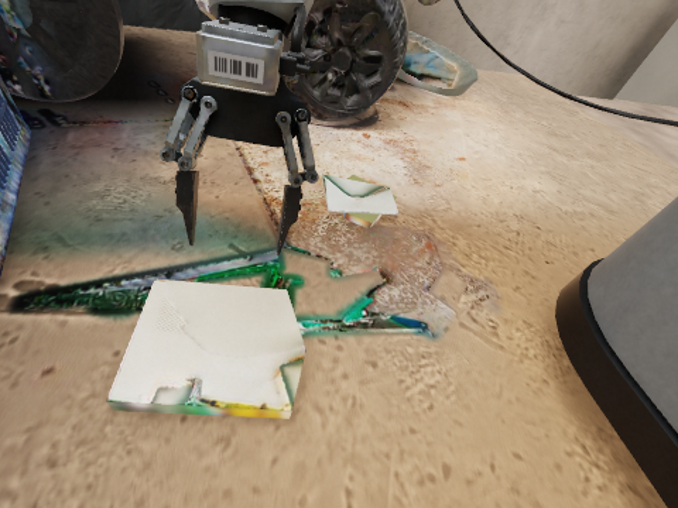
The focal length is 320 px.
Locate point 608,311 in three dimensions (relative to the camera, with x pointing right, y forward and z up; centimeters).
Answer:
(26.6, 34.6, -5.8)

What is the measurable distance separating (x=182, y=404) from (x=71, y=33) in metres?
0.630

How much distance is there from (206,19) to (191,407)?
2.186ft

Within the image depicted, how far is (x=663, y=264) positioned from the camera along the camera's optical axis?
307mm

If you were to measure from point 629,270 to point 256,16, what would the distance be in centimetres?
40.0

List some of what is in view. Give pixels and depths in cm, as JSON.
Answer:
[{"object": "off-white flat panel", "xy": [263, 346], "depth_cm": 31.8}, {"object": "flat white plate", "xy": [376, 199], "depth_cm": 55.4}]

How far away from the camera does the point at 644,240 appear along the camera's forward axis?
34.2cm

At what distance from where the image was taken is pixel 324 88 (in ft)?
2.262

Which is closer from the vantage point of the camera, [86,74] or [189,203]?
[189,203]

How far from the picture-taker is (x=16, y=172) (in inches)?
16.06

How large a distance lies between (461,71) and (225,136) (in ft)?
3.431

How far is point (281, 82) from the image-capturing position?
22.7cm

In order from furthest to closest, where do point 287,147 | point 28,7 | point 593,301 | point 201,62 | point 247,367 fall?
point 28,7 > point 593,301 > point 247,367 > point 287,147 > point 201,62

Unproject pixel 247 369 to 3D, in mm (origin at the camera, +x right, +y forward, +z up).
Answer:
(-89, 299, -109)

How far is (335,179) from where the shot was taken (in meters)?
0.570

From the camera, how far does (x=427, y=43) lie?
1112mm

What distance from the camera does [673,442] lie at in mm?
283

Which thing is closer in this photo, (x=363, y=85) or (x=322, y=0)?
(x=322, y=0)
